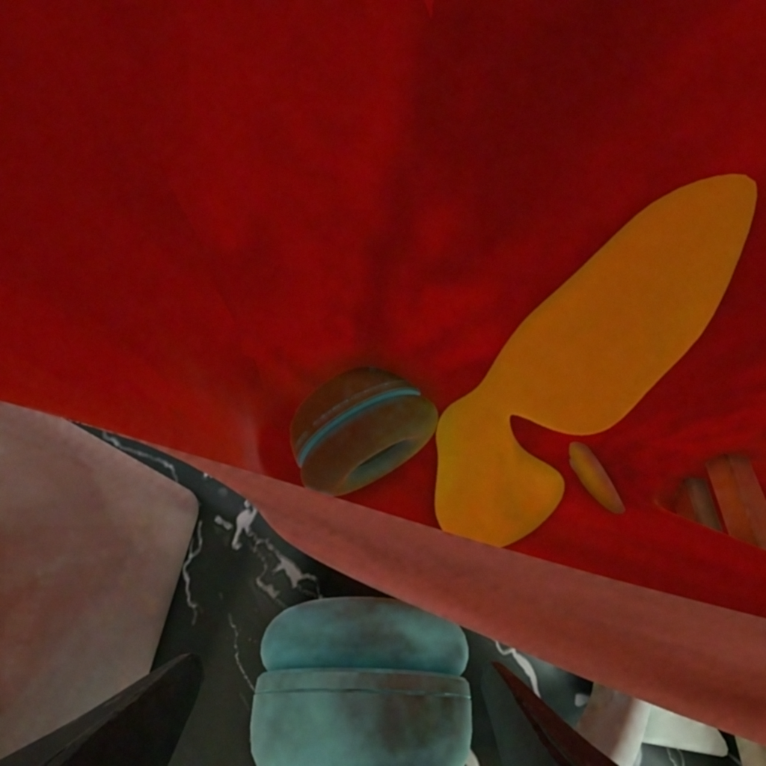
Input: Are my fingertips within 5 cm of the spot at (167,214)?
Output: no
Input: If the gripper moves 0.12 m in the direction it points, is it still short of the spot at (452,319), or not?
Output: no
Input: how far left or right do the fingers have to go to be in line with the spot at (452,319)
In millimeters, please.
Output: 39 mm right
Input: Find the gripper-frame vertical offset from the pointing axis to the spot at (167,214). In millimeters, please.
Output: 120 mm up
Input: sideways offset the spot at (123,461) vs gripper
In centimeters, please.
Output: 9.6 cm left
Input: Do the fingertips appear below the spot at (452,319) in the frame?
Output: yes
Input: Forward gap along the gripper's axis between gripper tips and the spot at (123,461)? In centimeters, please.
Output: ~5.3 cm
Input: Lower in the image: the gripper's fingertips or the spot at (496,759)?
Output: the spot at (496,759)
